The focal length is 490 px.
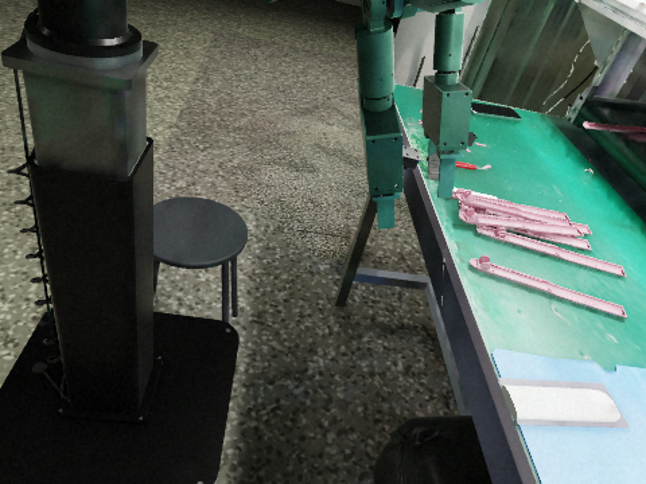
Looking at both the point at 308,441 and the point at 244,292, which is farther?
the point at 244,292

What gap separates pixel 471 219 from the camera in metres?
0.911

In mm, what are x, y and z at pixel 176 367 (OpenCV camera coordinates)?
(-346, 298, 1181)

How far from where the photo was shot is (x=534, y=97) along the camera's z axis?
2.142 m

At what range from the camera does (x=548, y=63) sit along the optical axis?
2.074 meters

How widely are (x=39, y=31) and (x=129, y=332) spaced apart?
512 millimetres

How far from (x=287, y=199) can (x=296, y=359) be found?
3.263 ft

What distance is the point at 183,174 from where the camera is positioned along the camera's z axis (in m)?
2.495

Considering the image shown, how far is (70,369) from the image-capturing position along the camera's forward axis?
0.960m

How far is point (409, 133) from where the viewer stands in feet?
3.991

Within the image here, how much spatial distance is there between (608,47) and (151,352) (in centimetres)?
149.1

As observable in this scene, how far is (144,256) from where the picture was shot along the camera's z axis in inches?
34.42

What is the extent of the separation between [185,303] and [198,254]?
59.3 cm

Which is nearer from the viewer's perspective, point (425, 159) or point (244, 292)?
point (425, 159)

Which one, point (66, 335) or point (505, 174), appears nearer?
point (66, 335)

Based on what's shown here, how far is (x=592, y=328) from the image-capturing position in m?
0.779

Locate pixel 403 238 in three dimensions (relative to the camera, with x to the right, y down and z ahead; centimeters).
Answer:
(40.0, -1.7, 246.1)
